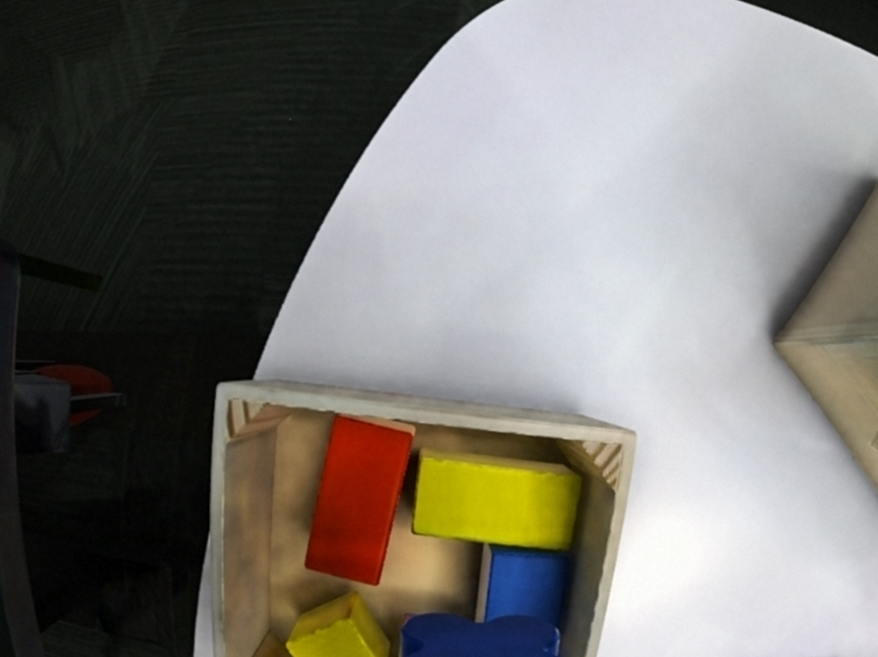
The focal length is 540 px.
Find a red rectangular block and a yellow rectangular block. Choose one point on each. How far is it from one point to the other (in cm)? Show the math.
Red rectangular block: at (361, 523), depth ≈ 18.6 cm
Yellow rectangular block: at (453, 505), depth ≈ 18.8 cm
Difference in the image plane ≈ 3.3 cm
Depth difference = 18.8 − 18.6 = 0.2 cm
Straight-line distance = √(difference in the image plane² + depth difference²) = √(3.3² + 0.2²) = 3.3 cm
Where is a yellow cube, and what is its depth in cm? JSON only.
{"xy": [322, 649], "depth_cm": 18.6}
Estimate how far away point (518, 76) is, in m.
0.21
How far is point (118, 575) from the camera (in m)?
0.83
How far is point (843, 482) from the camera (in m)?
0.23
